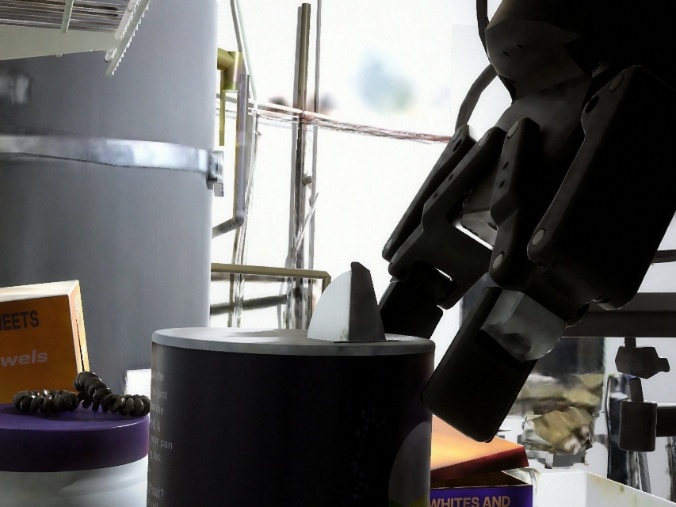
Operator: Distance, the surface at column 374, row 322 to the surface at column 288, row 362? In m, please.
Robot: Approx. 0.036 m
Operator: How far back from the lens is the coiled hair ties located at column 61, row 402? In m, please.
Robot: Approx. 0.496 m
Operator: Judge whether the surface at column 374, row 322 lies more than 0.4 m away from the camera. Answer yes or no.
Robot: No
